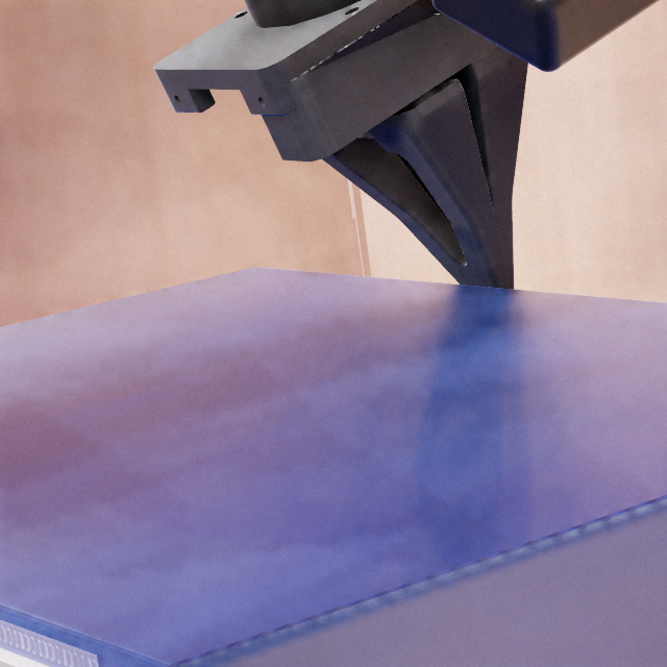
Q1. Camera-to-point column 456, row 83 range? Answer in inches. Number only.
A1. 24.0

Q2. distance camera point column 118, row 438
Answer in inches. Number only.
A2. 20.6

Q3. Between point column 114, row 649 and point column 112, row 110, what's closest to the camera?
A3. point column 114, row 649

